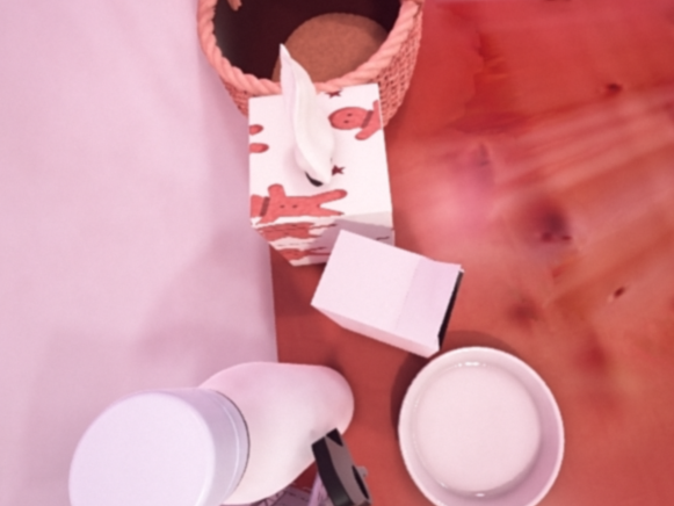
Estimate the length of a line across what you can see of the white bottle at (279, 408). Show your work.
Actual size ≈ 6.1 cm
Edges: (269, 362), (294, 479)
Size in pixels = √((294 - 269)² + (479 - 362)²) = 120 px
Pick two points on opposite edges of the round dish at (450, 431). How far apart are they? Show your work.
Actual size ≈ 13.8 cm
Edges: (399, 435), (563, 435)
Size in pixels = 563 - 399 = 164 px
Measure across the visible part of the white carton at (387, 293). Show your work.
Actual size ≈ 8.8 cm
Edges: (322, 274), (451, 313)
Size in pixels = √((451 - 322)² + (313 - 274)²) = 135 px
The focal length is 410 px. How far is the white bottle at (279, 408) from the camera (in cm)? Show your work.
Distance from the camera = focal length · actual size / size in pixels = 410 · 6.1 / 120 = 20.8 cm
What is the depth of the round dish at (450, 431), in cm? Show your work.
Distance from the camera = focal length · actual size / size in pixels = 410 · 13.8 / 164 = 34.5 cm
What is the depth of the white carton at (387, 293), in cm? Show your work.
Distance from the camera = focal length · actual size / size in pixels = 410 · 8.8 / 135 = 26.7 cm
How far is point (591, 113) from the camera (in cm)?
45.9
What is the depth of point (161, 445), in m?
0.134
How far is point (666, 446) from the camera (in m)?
0.367
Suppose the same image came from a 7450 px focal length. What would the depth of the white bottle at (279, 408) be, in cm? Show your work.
Distance from the camera = focal length · actual size / size in pixels = 7450 · 6.1 / 120 = 378.7 cm
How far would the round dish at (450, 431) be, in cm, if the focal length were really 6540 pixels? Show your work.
Distance from the camera = focal length · actual size / size in pixels = 6540 · 13.8 / 164 = 550.3 cm
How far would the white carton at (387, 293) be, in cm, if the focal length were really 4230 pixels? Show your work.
Distance from the camera = focal length · actual size / size in pixels = 4230 · 8.8 / 135 = 275.7 cm
